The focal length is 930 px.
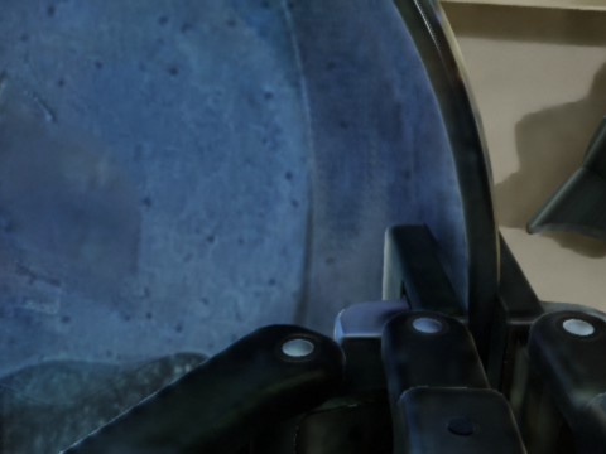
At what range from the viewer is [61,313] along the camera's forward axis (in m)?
0.233

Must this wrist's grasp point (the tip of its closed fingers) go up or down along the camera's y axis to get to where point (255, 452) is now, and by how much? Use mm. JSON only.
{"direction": "down", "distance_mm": 21}

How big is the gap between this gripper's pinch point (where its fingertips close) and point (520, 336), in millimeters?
38

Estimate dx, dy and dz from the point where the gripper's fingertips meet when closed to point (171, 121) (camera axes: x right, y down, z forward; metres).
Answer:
(-0.055, -0.032, 0.039)

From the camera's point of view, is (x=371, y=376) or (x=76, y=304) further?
(x=76, y=304)

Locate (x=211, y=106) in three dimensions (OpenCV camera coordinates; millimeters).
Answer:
(-20, -27, 207)

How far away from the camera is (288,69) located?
0.192 m

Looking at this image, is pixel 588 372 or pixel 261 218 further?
pixel 261 218

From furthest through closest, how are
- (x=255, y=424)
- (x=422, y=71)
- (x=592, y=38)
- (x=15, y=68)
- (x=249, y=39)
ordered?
(x=592, y=38)
(x=15, y=68)
(x=249, y=39)
(x=422, y=71)
(x=255, y=424)

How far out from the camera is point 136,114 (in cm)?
21.4

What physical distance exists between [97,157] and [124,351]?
0.158 ft

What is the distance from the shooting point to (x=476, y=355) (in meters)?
0.119

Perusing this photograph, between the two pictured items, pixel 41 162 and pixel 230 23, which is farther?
pixel 41 162

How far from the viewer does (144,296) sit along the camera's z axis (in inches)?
8.95

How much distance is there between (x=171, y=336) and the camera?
0.740 ft

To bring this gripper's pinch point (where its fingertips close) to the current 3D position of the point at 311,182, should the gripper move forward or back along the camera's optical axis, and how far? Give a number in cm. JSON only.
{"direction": "forward", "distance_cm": 2.7}

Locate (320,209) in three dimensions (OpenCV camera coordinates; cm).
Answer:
(0.4, -0.4, 20.0)

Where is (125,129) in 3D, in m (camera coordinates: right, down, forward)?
(-0.041, -0.023, 0.216)

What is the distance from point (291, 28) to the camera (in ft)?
0.606

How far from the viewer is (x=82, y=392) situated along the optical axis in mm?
230

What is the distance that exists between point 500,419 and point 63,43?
0.490 ft

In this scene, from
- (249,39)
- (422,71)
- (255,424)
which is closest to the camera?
(255,424)

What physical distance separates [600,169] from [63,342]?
34.0 centimetres

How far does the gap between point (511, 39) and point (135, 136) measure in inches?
14.45

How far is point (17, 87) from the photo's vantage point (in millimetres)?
219

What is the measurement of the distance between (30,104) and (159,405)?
133 mm

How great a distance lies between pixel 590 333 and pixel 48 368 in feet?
0.491
